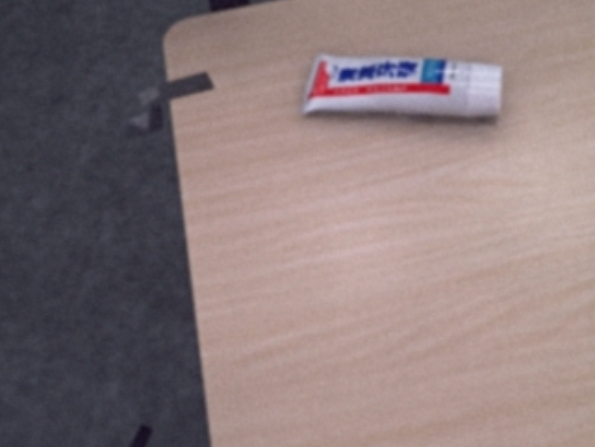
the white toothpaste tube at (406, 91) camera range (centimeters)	61
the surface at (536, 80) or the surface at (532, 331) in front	surface at (532, 331)
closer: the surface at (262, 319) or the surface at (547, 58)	surface at (262, 319)
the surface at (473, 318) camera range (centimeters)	53
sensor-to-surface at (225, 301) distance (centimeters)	55
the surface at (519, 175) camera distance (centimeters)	59
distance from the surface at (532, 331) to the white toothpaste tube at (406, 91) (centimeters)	20
